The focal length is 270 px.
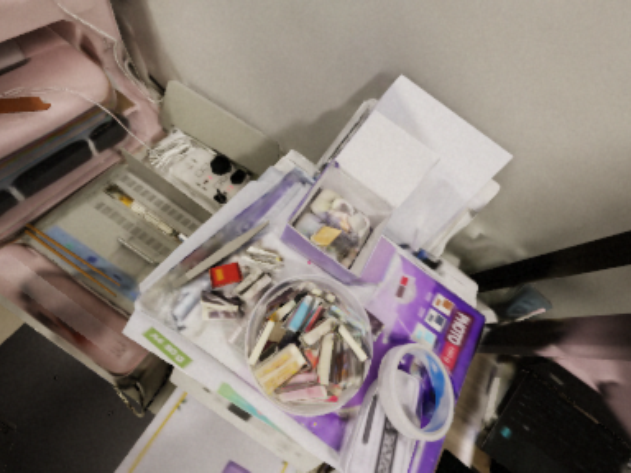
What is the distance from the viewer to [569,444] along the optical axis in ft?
2.06

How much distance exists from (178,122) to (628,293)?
977 millimetres

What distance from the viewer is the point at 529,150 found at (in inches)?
15.08

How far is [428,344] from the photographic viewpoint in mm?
334

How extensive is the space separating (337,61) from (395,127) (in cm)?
18.2

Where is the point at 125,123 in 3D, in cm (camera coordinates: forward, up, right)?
(61.9, 25.5, -43.2)

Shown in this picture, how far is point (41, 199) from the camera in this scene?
1.772 feet

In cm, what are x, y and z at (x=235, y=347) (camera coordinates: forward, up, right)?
(27.5, -11.1, -8.1)

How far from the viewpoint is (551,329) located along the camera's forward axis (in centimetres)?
33.6

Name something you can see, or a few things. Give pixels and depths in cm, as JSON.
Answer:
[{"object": "white power strip", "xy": [194, 178], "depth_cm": 69.9}, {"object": "grey slotted panel", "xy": [105, 204], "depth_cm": 59.8}, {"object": "purple open box", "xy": [386, 168], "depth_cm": 32.5}, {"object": "grey flat lid", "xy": [222, 128], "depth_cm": 66.8}]

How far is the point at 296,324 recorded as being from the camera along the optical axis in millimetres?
243

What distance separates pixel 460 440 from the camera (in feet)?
2.24

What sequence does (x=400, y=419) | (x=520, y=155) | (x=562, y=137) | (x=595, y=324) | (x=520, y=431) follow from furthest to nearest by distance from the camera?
(x=520, y=431)
(x=520, y=155)
(x=562, y=137)
(x=595, y=324)
(x=400, y=419)

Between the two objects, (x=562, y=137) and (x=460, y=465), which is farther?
(x=460, y=465)

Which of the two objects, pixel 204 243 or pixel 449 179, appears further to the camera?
pixel 449 179

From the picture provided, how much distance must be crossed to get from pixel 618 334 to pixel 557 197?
0.21 metres

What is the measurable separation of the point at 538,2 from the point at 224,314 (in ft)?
1.47

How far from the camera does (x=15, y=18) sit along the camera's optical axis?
416 millimetres
